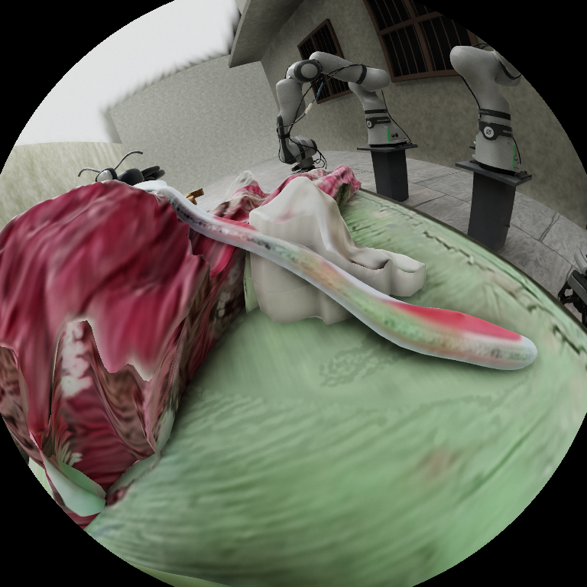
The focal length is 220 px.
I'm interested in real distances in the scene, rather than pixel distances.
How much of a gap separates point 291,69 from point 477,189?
841 millimetres

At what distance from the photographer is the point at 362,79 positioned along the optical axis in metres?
0.580

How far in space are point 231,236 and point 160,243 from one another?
0.024m

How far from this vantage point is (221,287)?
72 mm

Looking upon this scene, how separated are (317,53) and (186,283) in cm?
107.3

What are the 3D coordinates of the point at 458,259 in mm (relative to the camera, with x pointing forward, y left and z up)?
(70, -67, 14)

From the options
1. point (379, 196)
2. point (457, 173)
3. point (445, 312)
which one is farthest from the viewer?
point (457, 173)

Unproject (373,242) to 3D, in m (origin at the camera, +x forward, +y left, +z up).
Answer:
(0.094, -0.037, 0.023)

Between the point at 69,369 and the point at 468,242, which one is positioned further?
the point at 468,242

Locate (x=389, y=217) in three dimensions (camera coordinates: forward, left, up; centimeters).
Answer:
(10.7, -5.3, 4.2)

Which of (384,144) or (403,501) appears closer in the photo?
(403,501)

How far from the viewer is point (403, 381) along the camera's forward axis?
0.048 m

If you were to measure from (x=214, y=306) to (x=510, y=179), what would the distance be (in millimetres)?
797

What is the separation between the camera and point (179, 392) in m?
0.061

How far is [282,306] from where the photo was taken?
7.0cm

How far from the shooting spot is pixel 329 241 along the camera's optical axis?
60 millimetres

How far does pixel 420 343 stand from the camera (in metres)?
0.045

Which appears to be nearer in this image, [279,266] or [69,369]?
[69,369]

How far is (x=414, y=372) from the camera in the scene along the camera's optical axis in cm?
4.8

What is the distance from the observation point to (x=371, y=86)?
2.005 feet

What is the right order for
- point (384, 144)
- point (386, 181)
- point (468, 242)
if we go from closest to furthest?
point (468, 242), point (384, 144), point (386, 181)

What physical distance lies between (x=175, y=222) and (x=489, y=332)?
4.02 inches

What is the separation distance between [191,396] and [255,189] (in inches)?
4.96
